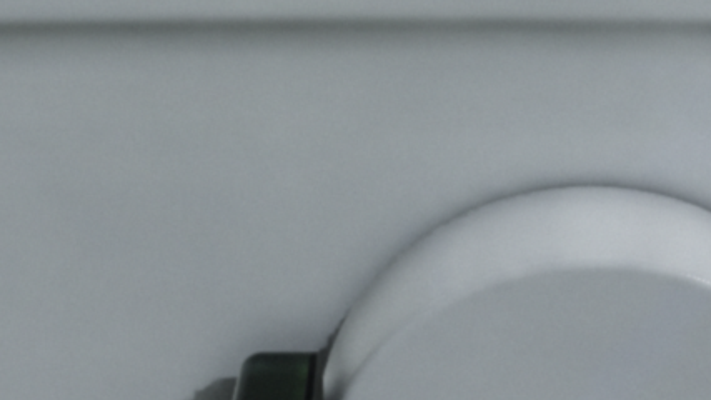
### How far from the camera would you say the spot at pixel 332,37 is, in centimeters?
16.8 cm from the camera.

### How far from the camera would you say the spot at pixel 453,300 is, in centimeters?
16.4 cm from the camera.

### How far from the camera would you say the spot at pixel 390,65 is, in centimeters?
17.0 cm from the camera.

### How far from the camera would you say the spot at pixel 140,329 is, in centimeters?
18.2 cm from the camera.

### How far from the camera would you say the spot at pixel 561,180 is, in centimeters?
17.4 cm from the camera.

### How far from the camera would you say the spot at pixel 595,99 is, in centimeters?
17.0 cm from the camera.

